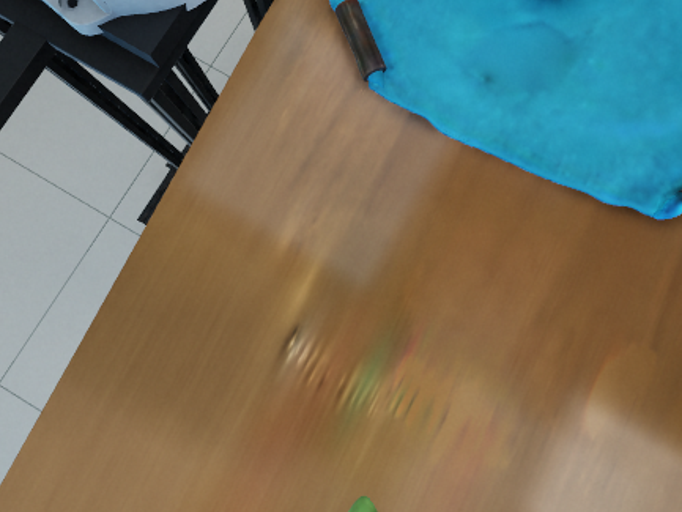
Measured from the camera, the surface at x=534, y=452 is twenty centimetres away.
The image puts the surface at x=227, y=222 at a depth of twenty-two centimetres.
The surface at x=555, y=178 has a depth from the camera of twenty-two centimetres.
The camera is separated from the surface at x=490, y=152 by twenty-two centimetres.
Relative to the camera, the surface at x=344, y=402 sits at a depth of twenty-one centimetres.
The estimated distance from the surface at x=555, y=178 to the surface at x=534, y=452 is sixteen centimetres.
